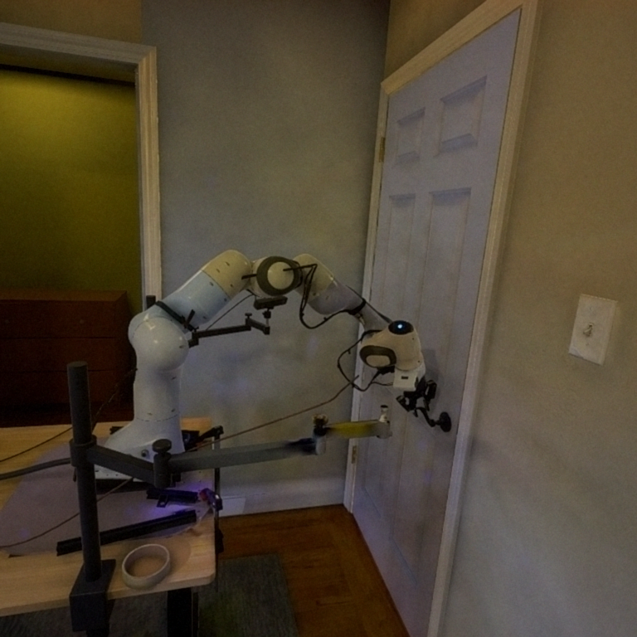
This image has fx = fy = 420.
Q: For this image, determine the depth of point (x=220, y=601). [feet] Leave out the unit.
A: 5.4
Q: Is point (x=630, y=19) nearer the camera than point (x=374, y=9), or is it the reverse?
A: point (x=630, y=19)
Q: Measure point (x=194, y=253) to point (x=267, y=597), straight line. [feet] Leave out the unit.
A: 4.8
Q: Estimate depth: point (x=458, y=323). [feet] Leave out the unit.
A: 4.1
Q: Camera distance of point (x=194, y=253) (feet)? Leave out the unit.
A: 5.9
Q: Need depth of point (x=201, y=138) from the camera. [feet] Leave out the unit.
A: 5.6
